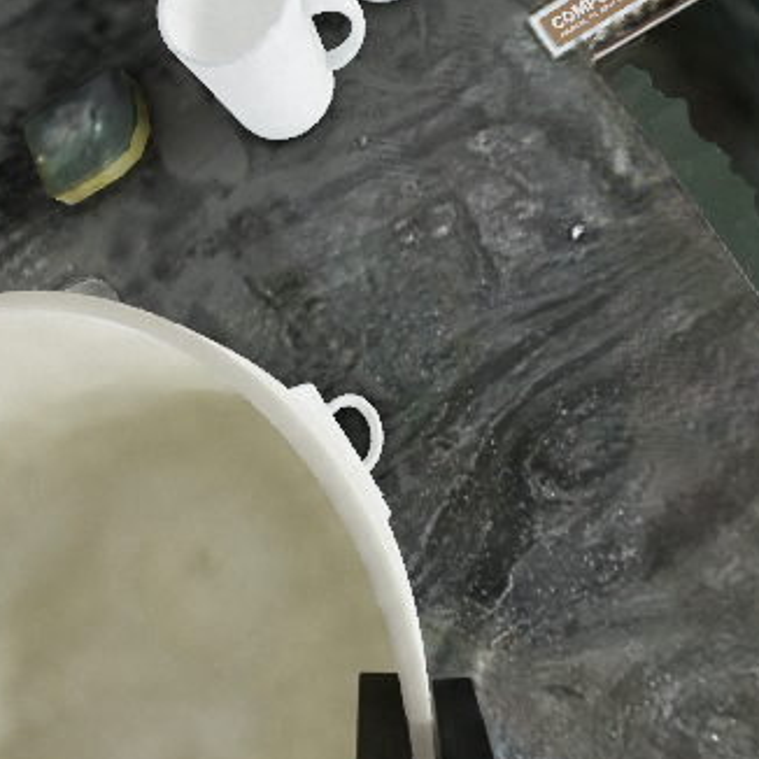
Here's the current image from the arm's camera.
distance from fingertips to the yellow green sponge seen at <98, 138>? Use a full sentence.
The yellow green sponge seen at <98, 138> is located 40.1cm from the end effector's fingertips.
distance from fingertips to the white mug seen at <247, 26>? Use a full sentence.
The white mug seen at <247, 26> is located 37.6cm from the end effector's fingertips.
